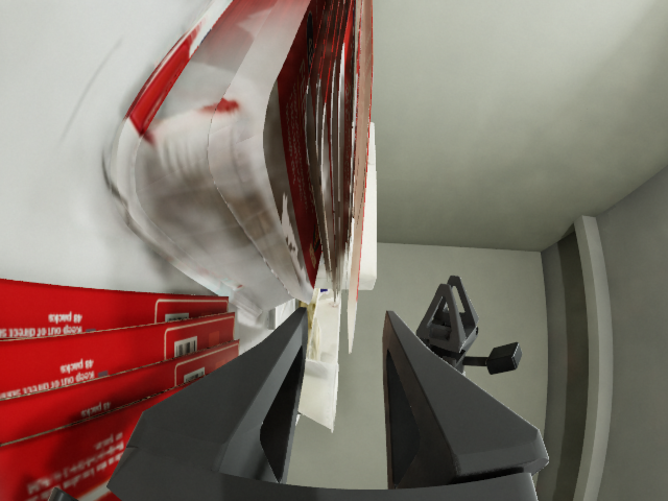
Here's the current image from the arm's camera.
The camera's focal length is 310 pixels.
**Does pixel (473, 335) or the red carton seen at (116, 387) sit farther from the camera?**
pixel (473, 335)

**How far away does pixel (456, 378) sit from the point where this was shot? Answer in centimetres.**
approx. 6.2 cm

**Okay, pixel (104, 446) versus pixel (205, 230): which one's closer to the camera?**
pixel (104, 446)

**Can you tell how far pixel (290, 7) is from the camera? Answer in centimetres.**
approx. 12.7 cm

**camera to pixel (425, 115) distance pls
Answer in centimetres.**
approx. 159.2 cm

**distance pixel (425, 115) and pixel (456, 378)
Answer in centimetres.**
approx. 179.3 cm

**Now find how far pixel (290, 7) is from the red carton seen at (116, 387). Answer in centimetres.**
approx. 18.7 cm

